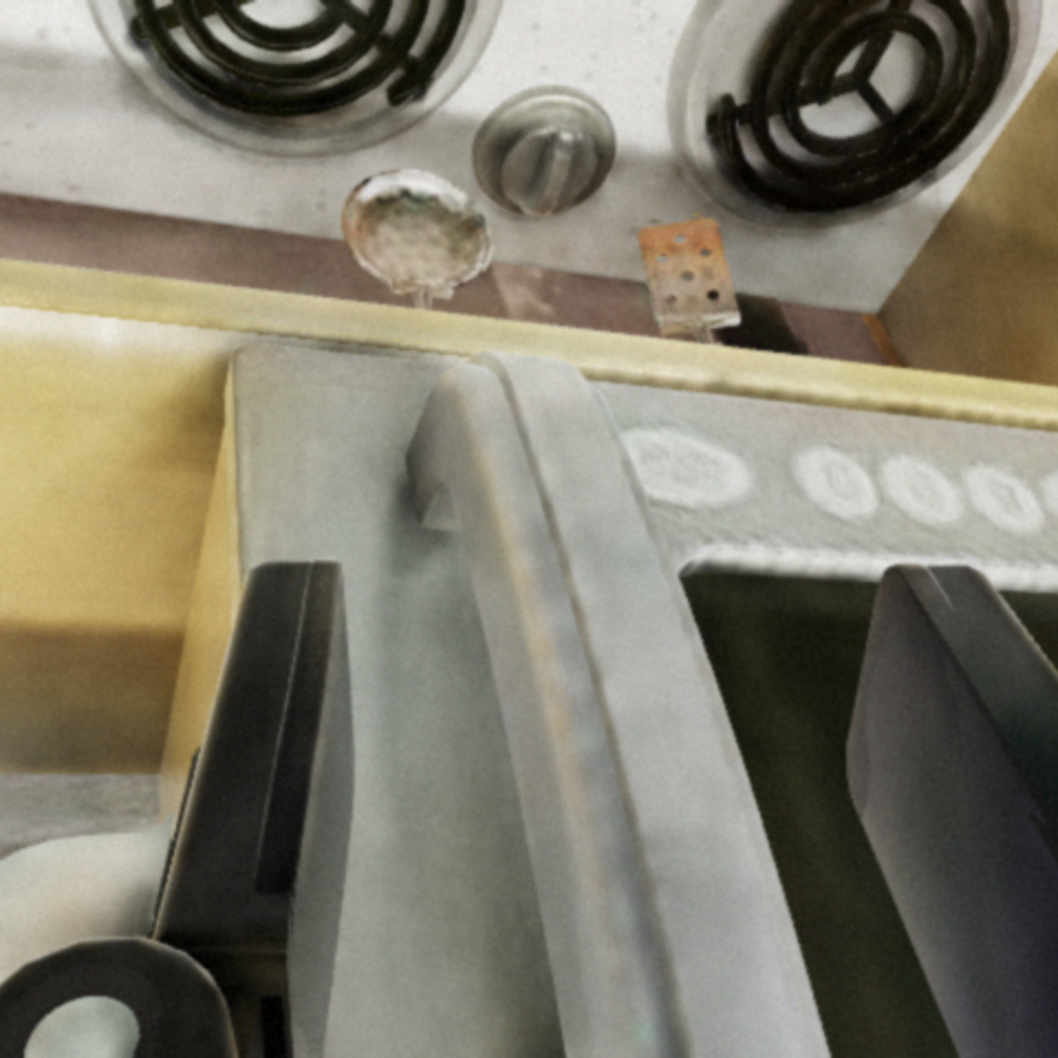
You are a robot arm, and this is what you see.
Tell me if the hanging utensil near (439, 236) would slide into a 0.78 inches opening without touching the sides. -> Nope.
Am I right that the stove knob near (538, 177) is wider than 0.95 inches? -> Yep.
